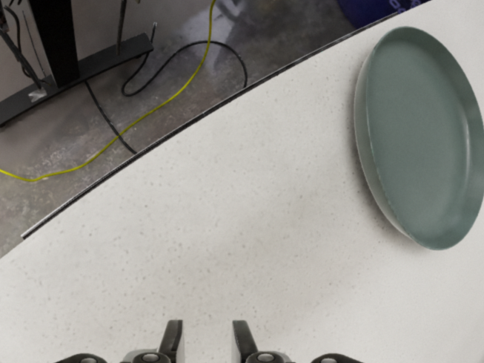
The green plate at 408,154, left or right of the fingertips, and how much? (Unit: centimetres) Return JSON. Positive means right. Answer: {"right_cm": 21.7}
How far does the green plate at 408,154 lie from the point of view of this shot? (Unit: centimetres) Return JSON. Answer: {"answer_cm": 31.1}
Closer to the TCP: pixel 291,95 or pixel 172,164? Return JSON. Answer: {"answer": "pixel 172,164"}
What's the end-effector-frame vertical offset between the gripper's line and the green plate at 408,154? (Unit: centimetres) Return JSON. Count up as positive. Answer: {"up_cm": 11.4}
